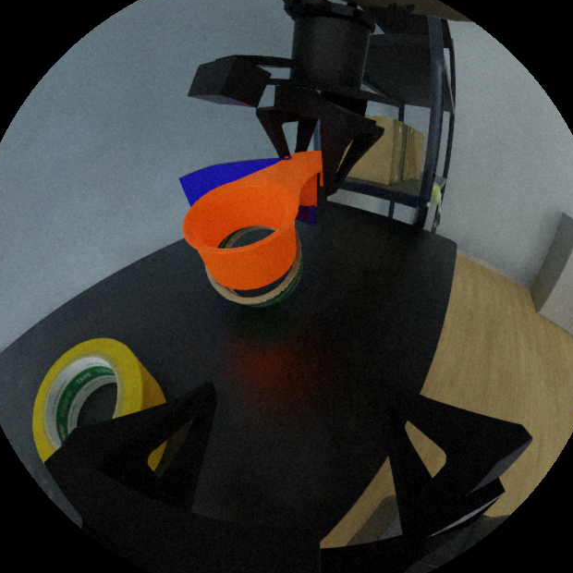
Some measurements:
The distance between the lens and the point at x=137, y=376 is 11 centimeters.
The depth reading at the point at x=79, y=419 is 10 centimeters.
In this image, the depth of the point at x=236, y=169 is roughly 19 centimeters.
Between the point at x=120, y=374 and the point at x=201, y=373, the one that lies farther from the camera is the point at x=201, y=373.
